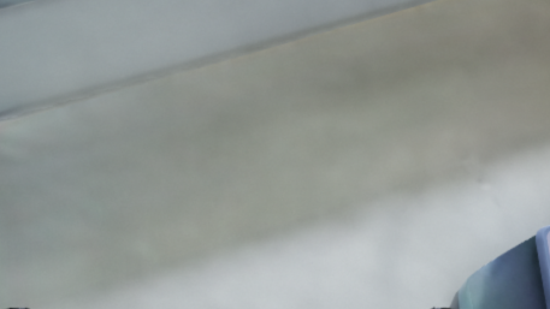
Q: Quick one: depth of point (498, 307) (inches)? Round it. Use a full sentence.
A: The distance between the lens and point (498, 307) is 13 inches.
Q: What's the range from the camera to point (513, 278) (inches)? Round it. Use a full sentence.
A: The range from the camera to point (513, 278) is 13 inches.
Q: What's the range from the camera to point (546, 232) (inches)? Round it. Use a full sentence.
A: Along the camera's viewing axis, point (546, 232) is 13 inches out.
Q: Range to point (544, 232) (inches)? Round it. Use a full sentence.
A: The photo places point (544, 232) at a depth of 13 inches.
Q: How far does point (544, 232) sit from point (498, 307) (inches)? Round it. Use a full sentence.
A: The 3D distance between point (498, 307) and point (544, 232) comes to 2 inches.
Q: Depth reading at point (490, 289) (inches)? Round it. Use a full sentence.
A: From the lens, point (490, 289) is about 13 inches away.
Q: what is distance of point (507, 279) to the camera
Report lengths in inches. Round it. Use a full sentence.
A: The distance from the camera to point (507, 279) is 13 inches.
